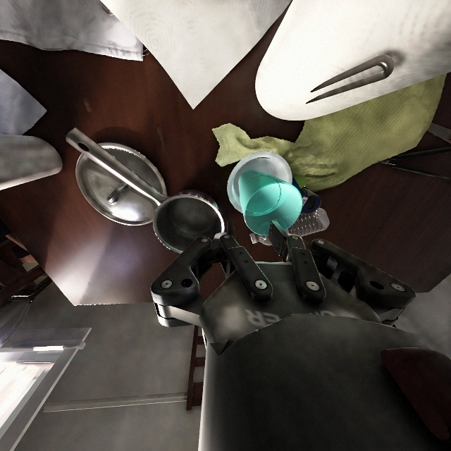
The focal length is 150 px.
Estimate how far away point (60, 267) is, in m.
0.462
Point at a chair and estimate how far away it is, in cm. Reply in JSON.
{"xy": [7, 273], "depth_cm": 41.7}
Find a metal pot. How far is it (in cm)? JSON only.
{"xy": [170, 227], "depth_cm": 38.1}
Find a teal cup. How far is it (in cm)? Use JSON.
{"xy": [281, 196], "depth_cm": 27.0}
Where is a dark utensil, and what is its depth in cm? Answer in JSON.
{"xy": [406, 168], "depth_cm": 34.5}
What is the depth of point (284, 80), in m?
0.178
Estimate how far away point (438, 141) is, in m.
0.339
